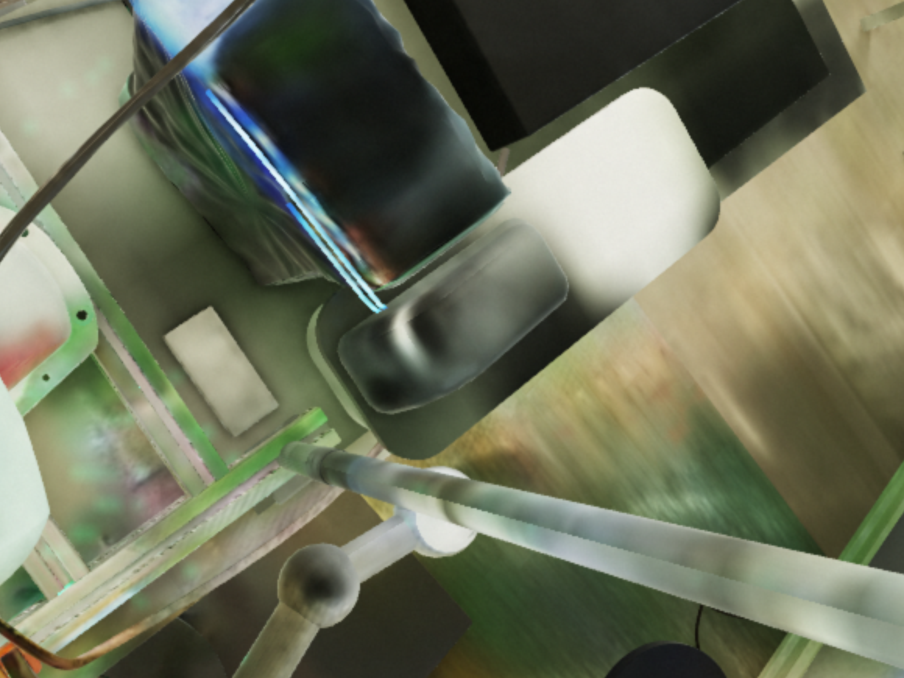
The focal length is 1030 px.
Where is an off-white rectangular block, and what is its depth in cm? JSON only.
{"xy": [240, 393], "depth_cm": 92.5}
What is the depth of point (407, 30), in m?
1.039
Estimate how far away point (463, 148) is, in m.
0.806
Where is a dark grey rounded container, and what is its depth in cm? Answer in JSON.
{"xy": [407, 349], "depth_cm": 78.6}
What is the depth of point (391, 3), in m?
1.033
